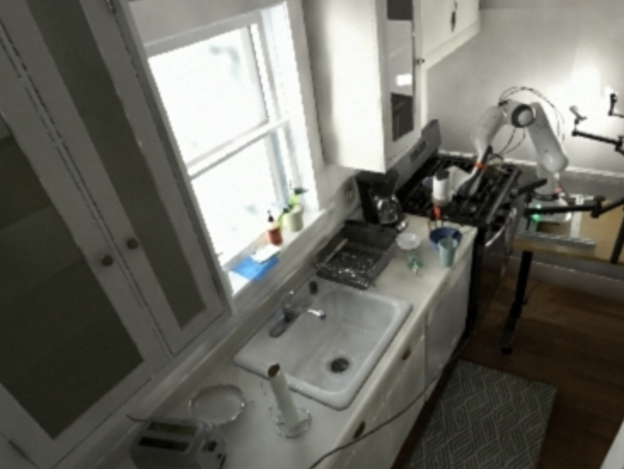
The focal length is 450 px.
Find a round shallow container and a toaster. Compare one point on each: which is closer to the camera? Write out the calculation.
Round shallow container: pixel (227, 403), depth ≈ 168.5 cm
Toaster: pixel (193, 442), depth ≈ 136.2 cm
Depths: 136.2 < 168.5
Closer: toaster
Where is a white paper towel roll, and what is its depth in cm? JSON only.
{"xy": [287, 405], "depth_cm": 149.2}
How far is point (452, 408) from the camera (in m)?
2.622
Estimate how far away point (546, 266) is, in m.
3.325
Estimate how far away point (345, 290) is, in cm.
212.9
